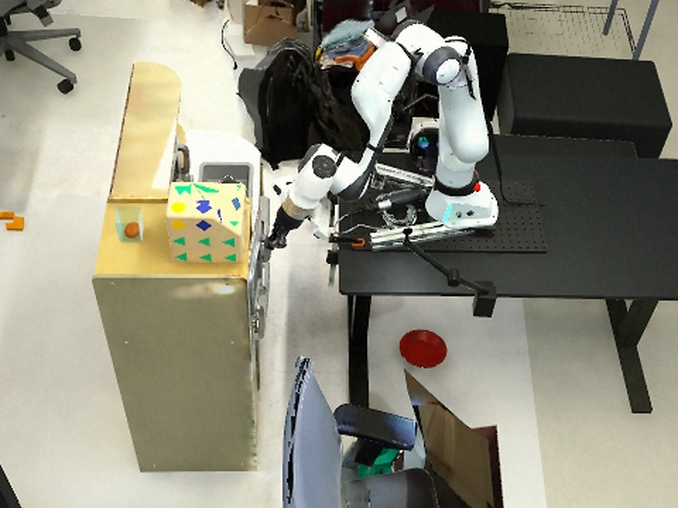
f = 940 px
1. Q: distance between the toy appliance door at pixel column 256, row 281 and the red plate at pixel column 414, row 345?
103 centimetres
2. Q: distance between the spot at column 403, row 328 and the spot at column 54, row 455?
131 centimetres
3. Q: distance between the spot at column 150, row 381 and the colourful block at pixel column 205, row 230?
62 centimetres
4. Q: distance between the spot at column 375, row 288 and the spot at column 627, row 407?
119 centimetres
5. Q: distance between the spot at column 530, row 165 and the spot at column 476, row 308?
64 centimetres
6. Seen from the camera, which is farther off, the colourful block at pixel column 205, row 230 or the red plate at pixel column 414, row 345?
the red plate
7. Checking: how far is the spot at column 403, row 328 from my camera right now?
355 centimetres
